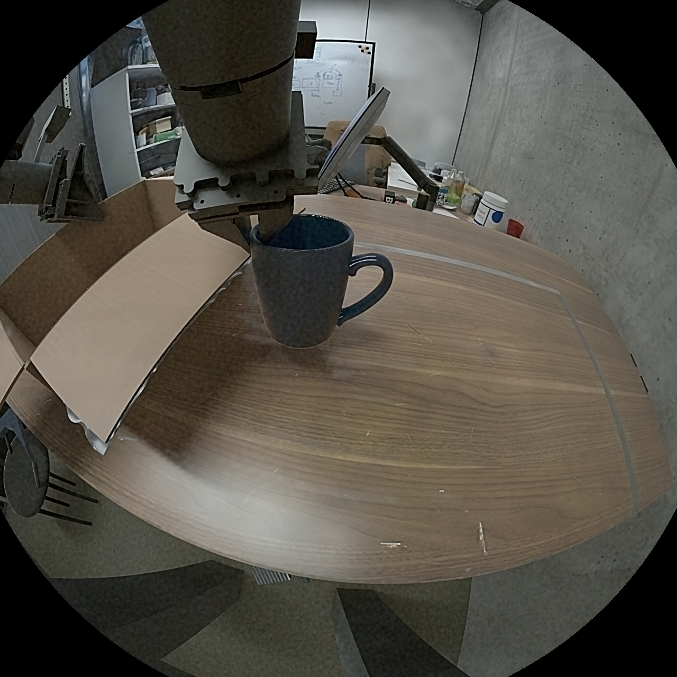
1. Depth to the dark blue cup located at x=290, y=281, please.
180 millimetres
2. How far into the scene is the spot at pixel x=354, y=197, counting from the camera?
960 millimetres
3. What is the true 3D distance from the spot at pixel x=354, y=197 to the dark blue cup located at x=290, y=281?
954 millimetres
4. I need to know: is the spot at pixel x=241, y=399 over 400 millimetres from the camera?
no
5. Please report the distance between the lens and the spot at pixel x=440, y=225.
557 millimetres
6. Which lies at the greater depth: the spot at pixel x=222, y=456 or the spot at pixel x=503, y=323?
the spot at pixel x=503, y=323
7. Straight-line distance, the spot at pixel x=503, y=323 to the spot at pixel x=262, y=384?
350 millimetres
